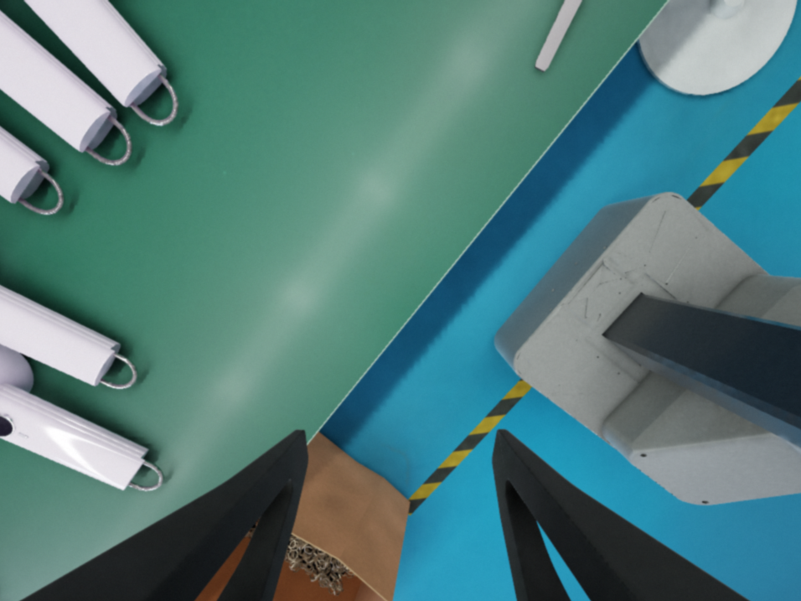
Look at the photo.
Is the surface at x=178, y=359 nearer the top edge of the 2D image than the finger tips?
Yes.
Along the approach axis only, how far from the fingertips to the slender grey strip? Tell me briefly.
Estimated 20.2 cm.
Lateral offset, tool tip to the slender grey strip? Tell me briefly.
About 9.7 cm to the right, I think.
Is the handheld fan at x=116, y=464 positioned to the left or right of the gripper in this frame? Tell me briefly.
Hmm, left.
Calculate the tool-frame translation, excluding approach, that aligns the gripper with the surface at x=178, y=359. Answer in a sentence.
You'd move 19.6 cm to the left and 6.6 cm down.
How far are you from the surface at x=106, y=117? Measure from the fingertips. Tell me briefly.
roughly 29.8 cm
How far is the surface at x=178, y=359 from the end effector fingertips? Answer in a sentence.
I estimate 26.0 cm.
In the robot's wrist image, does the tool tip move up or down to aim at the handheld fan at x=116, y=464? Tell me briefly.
Down, as the camera sees it.
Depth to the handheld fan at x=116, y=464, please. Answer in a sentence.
It's about 28.2 cm away.
